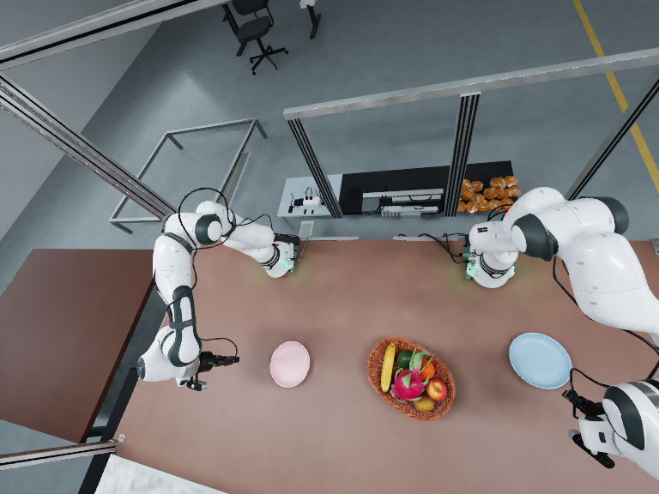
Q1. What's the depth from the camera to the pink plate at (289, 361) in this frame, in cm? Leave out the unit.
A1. 134.2

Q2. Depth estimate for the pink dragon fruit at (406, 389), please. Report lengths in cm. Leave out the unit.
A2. 106.2

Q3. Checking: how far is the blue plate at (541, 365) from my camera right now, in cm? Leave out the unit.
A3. 107.4

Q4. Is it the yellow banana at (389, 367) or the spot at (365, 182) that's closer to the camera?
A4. yellow banana at (389, 367)

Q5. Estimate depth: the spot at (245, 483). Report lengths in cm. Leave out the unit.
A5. 116.4

